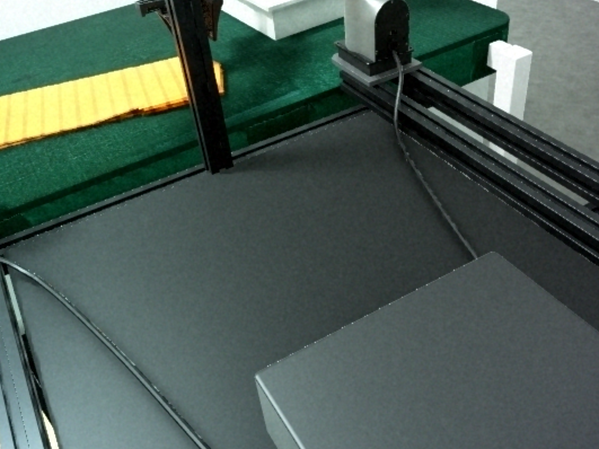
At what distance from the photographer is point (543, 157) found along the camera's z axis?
0.717m

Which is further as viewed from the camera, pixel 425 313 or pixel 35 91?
pixel 35 91

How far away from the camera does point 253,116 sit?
3.005 ft

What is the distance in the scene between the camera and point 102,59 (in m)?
1.129

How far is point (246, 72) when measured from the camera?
1.030 meters

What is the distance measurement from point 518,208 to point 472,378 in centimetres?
29.8

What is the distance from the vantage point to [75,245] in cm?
70.3

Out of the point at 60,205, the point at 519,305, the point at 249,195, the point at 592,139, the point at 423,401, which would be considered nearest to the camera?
the point at 423,401

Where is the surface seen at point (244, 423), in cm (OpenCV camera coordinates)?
(-4.4, 15.9, 50.6)

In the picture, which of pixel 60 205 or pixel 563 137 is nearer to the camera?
pixel 60 205

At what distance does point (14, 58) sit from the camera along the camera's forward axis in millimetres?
1171

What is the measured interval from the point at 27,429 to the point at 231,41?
32.02 inches

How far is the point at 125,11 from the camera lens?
130.6 cm

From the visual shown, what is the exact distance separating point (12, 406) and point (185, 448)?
5.87 inches

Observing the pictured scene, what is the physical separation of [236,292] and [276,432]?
7.35 inches

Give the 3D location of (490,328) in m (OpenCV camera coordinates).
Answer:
(0.142, 0.078, 0.466)

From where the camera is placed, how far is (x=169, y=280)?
0.644m
